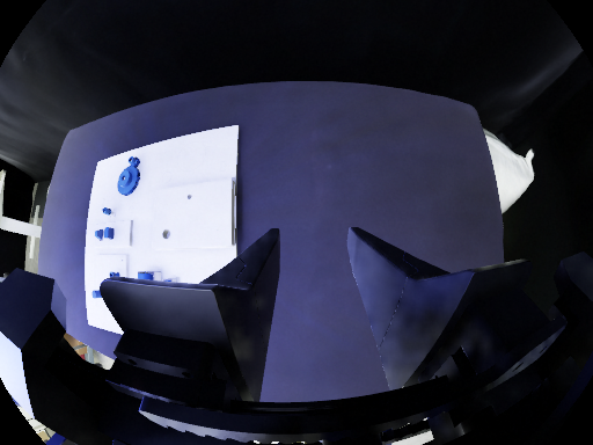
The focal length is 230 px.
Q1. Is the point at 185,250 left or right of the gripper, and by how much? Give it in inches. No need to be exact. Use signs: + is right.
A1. -7

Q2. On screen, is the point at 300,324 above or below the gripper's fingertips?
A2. Below.

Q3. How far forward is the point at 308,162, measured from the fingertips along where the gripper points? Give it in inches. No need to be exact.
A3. 11

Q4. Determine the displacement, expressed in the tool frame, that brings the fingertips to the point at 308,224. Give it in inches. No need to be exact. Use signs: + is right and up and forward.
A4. 1, -4, 8

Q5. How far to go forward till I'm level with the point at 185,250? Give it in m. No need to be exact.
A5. 0.20

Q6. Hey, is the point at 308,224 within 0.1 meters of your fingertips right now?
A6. No.

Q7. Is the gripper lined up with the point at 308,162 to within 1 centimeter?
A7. No.

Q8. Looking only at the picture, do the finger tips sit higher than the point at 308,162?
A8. No.

